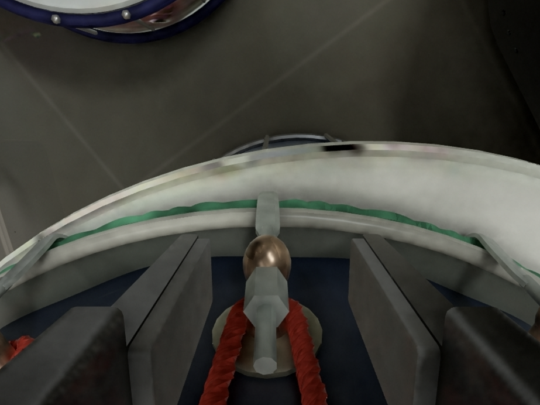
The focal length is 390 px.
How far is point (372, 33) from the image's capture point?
592 millimetres

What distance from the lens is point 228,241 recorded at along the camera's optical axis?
0.491 feet

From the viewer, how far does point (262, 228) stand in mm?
122

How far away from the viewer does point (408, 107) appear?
620mm

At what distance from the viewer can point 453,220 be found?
165mm

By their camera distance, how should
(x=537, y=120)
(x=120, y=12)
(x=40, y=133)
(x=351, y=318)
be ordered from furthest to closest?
(x=40, y=133) → (x=537, y=120) → (x=120, y=12) → (x=351, y=318)

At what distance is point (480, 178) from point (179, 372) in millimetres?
142

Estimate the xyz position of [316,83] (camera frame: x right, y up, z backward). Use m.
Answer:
(0.072, 0.186, -0.612)

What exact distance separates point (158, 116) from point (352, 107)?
310mm

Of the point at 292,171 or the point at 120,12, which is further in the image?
the point at 120,12

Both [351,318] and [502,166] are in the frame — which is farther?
[502,166]

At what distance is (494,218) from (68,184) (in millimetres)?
659

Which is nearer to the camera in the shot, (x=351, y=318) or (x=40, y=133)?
(x=351, y=318)

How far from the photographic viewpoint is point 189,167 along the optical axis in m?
0.163

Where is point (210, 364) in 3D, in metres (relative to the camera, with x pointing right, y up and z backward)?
(-0.016, -0.043, -0.103)

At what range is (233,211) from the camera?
0.472 ft

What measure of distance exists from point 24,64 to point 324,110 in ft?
1.542

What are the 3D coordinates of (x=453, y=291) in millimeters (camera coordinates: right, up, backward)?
(75, -36, -156)

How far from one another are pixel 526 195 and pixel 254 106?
50.2 centimetres

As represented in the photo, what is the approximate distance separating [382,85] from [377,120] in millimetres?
53

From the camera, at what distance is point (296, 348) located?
0.325ft

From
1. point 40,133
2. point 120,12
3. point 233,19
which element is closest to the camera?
point 120,12

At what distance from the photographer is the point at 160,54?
60.4 centimetres
